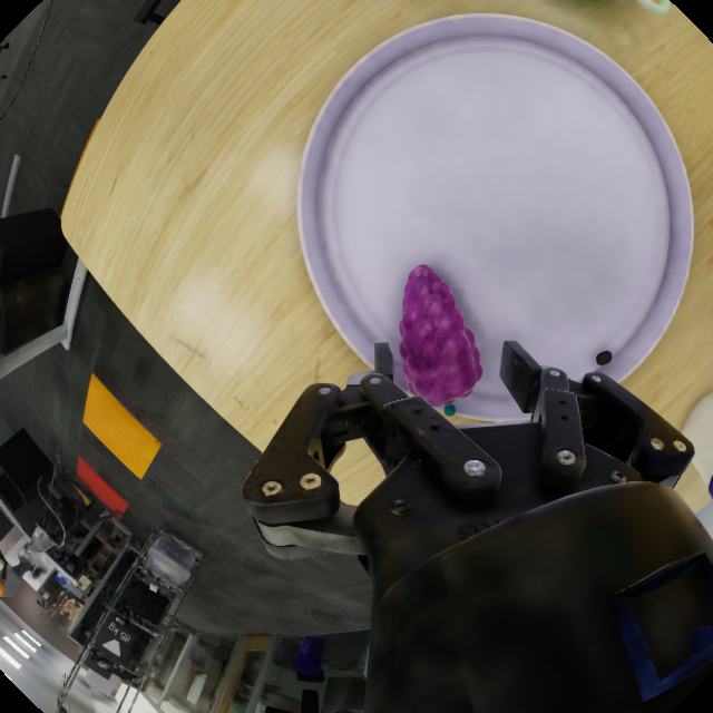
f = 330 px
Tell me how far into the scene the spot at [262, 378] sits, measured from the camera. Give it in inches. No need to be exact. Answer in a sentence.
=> The spot at [262, 378] has a depth from the camera of 9 in.
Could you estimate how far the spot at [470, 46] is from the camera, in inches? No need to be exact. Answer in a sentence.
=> Along the camera's viewing axis, the spot at [470, 46] is 5 in out.
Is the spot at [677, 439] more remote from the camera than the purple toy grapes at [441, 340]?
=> no
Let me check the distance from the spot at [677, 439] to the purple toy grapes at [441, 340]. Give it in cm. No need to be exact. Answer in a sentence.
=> The purple toy grapes at [441, 340] lies at a distance from the spot at [677, 439] of about 12 cm.
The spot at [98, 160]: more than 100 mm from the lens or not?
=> yes
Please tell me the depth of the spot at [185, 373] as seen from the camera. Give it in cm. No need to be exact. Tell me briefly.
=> The spot at [185, 373] sits 25 cm from the camera.
